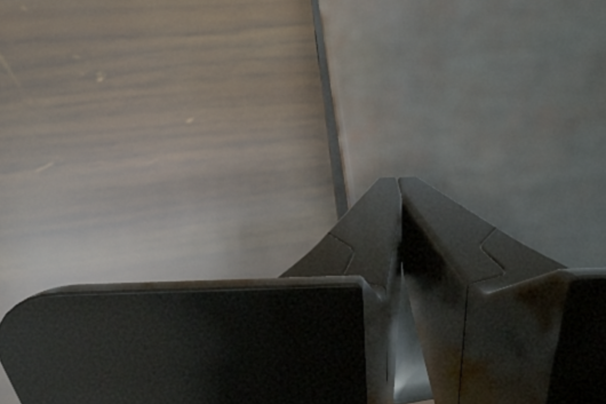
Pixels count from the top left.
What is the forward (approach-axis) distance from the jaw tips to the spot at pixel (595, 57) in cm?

approx. 4.5 centimetres

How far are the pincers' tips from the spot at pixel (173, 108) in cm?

approx. 10.4 centimetres

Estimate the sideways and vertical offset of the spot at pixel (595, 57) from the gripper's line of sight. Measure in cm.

5.9 centimetres right / 2.2 centimetres up

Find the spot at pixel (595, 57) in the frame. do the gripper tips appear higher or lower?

lower

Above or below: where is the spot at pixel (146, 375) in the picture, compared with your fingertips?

below

